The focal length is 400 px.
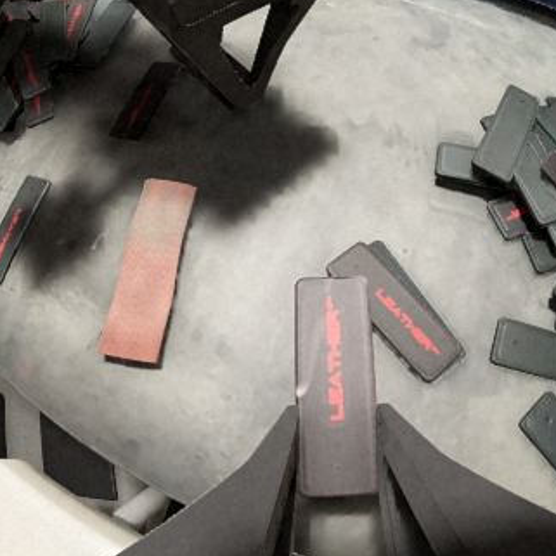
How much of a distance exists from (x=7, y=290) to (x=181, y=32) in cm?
16.2

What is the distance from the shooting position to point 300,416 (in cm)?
10.6

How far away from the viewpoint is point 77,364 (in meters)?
0.165

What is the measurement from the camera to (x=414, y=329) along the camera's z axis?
0.154 m

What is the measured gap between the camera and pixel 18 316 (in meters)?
0.174

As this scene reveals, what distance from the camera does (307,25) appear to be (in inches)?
8.95

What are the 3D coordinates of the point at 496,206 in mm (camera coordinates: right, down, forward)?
(106, -31, 169)

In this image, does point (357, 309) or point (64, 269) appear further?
point (64, 269)

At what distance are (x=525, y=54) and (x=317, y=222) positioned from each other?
20.5cm

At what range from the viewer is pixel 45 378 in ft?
0.536

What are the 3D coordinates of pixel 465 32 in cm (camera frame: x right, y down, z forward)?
(13.3, -17.0, 21.9)

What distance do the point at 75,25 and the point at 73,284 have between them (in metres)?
0.191

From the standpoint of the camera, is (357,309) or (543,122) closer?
(357,309)

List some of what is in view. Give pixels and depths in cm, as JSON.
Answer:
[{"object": "reddish rectangular strip", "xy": [139, 302], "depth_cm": 16.5}, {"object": "leather tag", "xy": [345, 355], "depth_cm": 11.0}]

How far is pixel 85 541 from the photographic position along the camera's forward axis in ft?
0.753

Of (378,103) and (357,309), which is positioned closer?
(357,309)

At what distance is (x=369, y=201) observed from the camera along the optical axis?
0.180 meters

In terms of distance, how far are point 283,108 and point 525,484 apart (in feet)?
0.732
